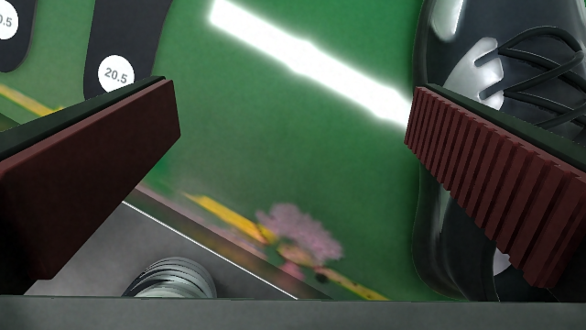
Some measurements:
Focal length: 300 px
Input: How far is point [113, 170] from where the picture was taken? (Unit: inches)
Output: 2.7 inches
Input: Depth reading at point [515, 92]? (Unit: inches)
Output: 5.4 inches
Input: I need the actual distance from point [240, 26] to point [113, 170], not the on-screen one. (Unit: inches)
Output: 7.1 inches
